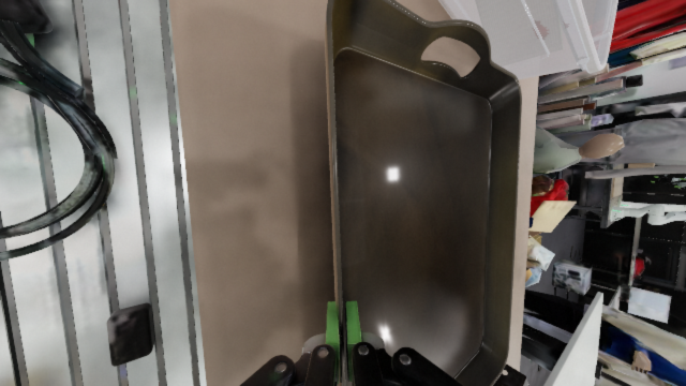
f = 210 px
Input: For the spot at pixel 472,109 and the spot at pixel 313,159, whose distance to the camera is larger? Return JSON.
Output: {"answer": "spot at pixel 472,109"}
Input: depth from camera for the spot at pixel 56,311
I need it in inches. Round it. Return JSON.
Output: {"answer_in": 8}
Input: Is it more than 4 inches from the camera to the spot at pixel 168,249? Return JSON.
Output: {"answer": true}
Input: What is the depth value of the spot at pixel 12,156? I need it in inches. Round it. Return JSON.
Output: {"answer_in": 7}
